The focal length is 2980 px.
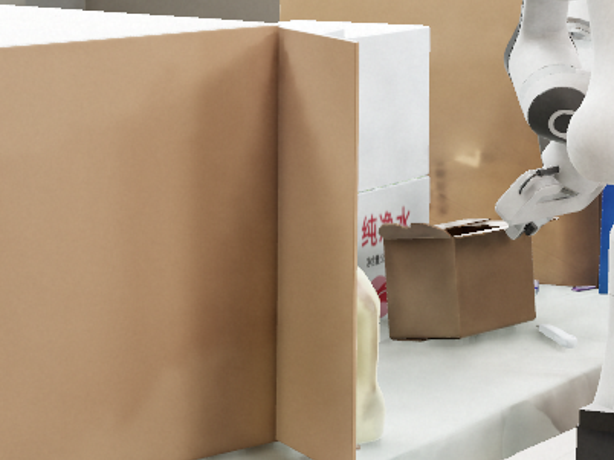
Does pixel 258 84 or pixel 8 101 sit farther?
pixel 258 84

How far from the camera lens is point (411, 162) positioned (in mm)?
4387

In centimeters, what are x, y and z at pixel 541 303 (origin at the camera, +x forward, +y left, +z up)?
(449.8, -35.4, -11.1)

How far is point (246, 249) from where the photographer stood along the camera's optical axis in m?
3.427

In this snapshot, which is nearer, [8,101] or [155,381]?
[8,101]

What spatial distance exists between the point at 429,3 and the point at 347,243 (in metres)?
1.492

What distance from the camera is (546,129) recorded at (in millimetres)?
3978

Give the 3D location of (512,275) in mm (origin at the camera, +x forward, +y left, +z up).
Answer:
(4240, -292, -65)

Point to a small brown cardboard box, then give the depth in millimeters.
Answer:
(471, 298), 4154 millimeters

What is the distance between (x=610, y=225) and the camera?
14.949 ft

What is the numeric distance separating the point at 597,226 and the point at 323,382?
1342mm

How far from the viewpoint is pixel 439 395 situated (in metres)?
3.794

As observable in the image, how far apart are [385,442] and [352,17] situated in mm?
1397

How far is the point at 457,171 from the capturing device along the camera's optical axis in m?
4.717

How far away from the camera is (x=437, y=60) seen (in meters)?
4.711

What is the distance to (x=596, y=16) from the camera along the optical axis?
3.587m

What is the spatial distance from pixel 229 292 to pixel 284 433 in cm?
18.5

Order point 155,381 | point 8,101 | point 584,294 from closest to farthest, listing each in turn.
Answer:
point 8,101
point 155,381
point 584,294
